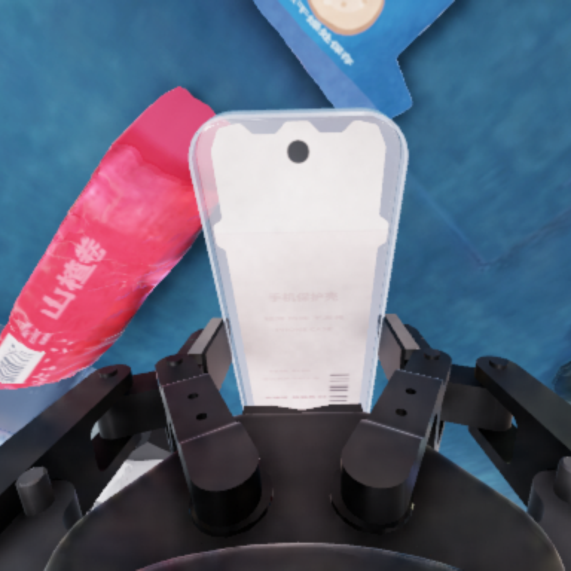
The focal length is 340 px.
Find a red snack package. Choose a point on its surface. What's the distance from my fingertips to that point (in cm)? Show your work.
Where the fingertips would meet: at (304, 336), depth ~ 15.6 cm
Red snack package: at (143, 211), depth ~ 14.9 cm
Ahead = object depth - fingertip depth = 14.9 - 15.6 = -0.7 cm
Right of the fingertips ~ -7.0 cm
Down from the fingertips ~ -5.5 cm
Distance = sqrt(ahead**2 + right**2 + down**2) = sqrt((-0.7)**2 + (-7.0)**2 + (-5.5)**2) = 8.9 cm
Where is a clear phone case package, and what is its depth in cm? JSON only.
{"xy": [344, 185], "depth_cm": 10.9}
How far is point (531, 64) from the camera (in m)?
0.17
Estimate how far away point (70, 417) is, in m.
0.09
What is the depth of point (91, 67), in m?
0.17
